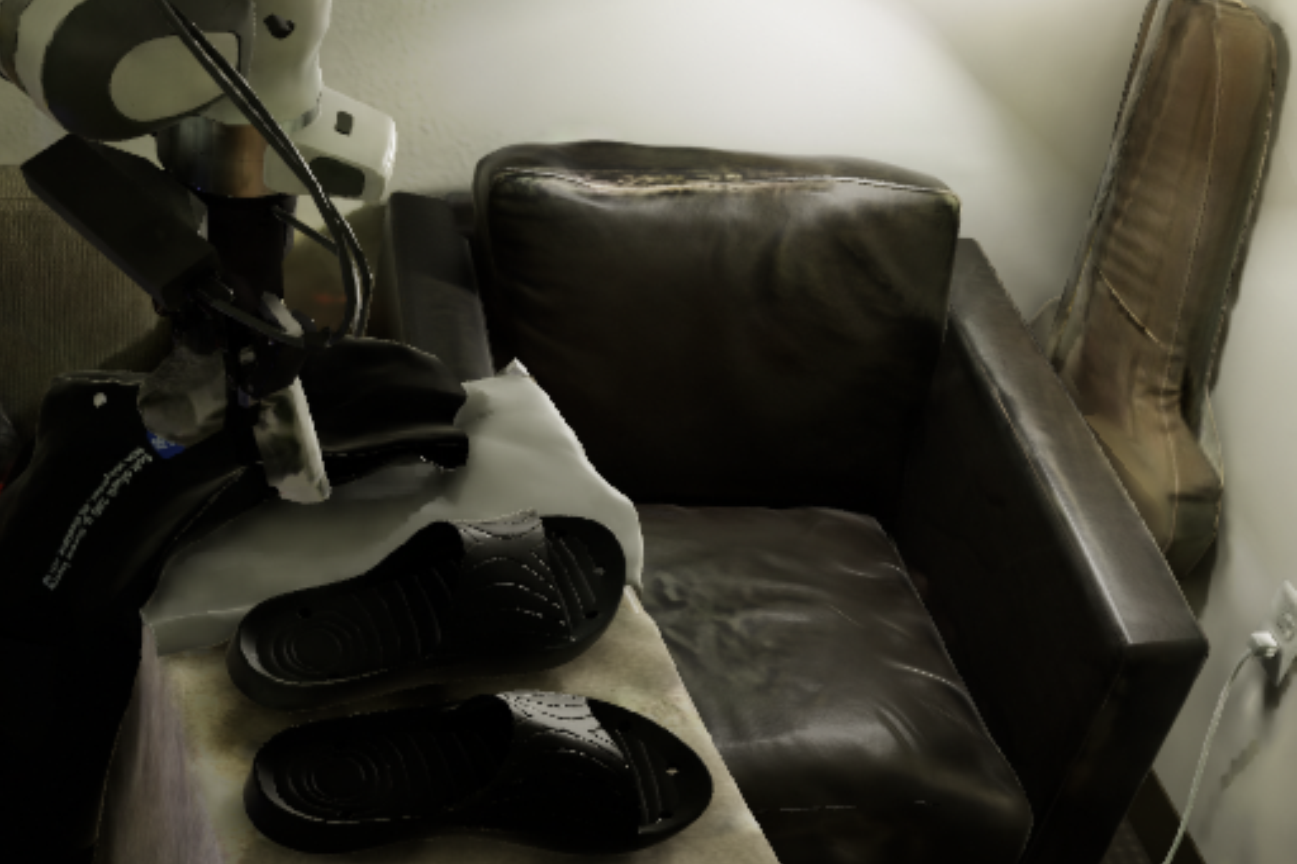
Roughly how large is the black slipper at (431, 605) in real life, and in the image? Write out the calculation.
Actual size ≈ 29.1 cm
Edges: (230, 640), (625, 573)
Size in the image = √((625 − 230)² + (640 − 573)²) = 401 px
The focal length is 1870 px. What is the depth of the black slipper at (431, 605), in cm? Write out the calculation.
Depth = focal length × actual size ÷ size in the image = 1870 × 29.1 ÷ 401 = 135.7 cm
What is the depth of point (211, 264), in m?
0.961
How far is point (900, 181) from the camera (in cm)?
236.0
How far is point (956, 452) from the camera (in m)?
2.399
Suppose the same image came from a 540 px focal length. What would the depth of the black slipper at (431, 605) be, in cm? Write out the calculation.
Depth = focal length × actual size ÷ size in the image = 540 × 29.1 ÷ 401 = 39.2 cm
